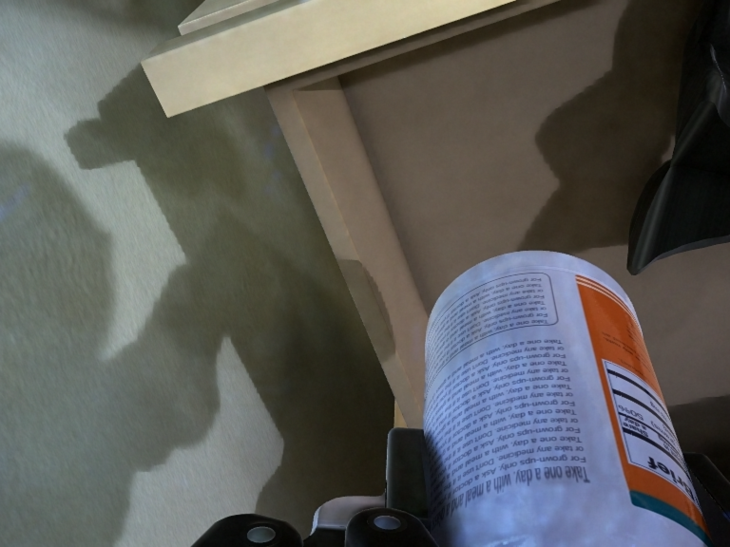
How far apart, point to point, are the point at (457, 373) and the point at (474, 485)? Give it in cm. Roughly is fine.
3 centimeters.
Any idea how far the point at (32, 154) is from the point at (55, 8)? Give it in cm. Roughly is fine.
10 centimeters.
i need the depth for the point at (457, 373)
Give it in cm. Roughly is fine.
16 centimeters.
Would you say the point at (32, 154) lies more than 80 centimeters from where the camera is?
No.
distance from camera to the point at (218, 505)? Give it in cm. Roughly is fine.
43 centimeters.
The point at (213, 69) is how far from the point at (514, 235)? Give it in cm. Roughly is fine.
19 centimeters.
